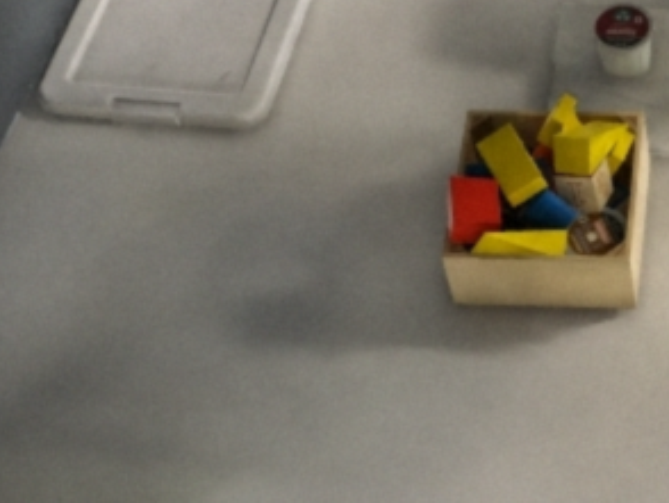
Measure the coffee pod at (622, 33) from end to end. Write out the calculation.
Physical size ≈ 6.0 cm
Endpoints: (622, 2), (622, 79)
Size in the image = 79 - 2 = 77 px
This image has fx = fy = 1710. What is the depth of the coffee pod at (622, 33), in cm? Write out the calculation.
Distance from the camera = focal length × physical size / size in the image = 1710 × 6.0 / 77 = 133.2 cm
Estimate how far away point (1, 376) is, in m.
1.248
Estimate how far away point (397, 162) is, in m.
1.326
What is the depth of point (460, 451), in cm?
115.9
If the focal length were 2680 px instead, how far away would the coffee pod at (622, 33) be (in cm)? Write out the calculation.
Distance from the camera = focal length × physical size / size in the image = 2680 × 6.0 / 77 = 208.8 cm
